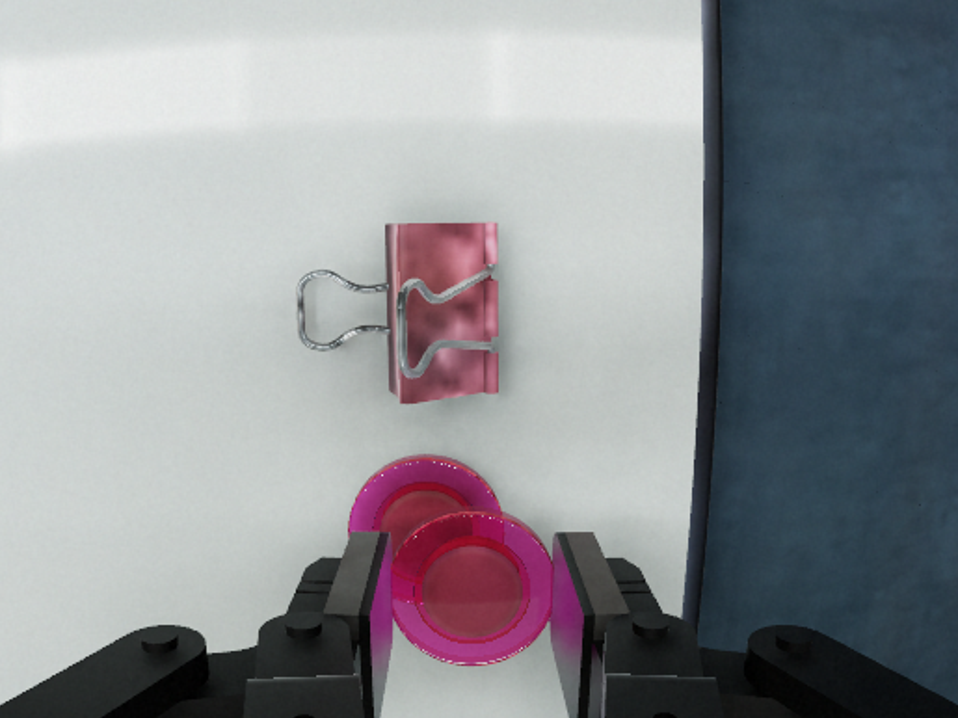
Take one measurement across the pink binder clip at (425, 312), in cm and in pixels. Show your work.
Real size ~ 3.8 cm
Opposite edges: (296, 312), (498, 312)
Apparent size = 498 - 296 = 202 px
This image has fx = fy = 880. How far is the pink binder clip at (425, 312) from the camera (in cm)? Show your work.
Depth = focal length * real size / apparent size = 880 * 3.8 / 202 = 16.6 cm
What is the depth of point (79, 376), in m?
0.17
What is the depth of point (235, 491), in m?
0.17
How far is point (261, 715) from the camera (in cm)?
8.1
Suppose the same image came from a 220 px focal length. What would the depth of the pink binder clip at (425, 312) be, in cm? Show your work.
Depth = focal length * real size / apparent size = 220 * 3.8 / 202 = 4.1 cm
